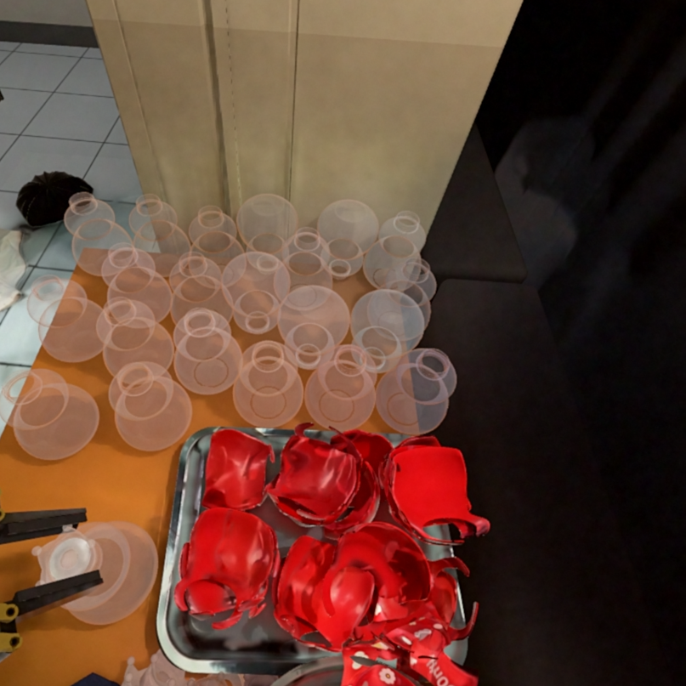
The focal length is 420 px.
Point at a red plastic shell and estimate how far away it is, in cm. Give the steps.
Position in the image: (232, 554)
Edges: (187, 558), (265, 581)
Size in the image = √((265 - 187)² + (581 - 558)²) = 81 px
Real size ≈ 9.1 cm
Distance from the camera = focal length · real size / size in the image = 420 · 9.1 / 81 = 47.2 cm
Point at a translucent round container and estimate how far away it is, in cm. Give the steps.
Position in the image: (73, 343)
Edges: (64, 278), (66, 362)
Size in the image = √((66 - 64)² + (362 - 278)²) = 84 px
Real size ≈ 12.4 cm
Distance from the camera = focal length · real size / size in the image = 420 · 12.4 / 84 = 62.0 cm
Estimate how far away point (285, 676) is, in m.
0.400
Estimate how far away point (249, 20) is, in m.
0.509
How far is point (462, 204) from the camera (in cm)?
95.3
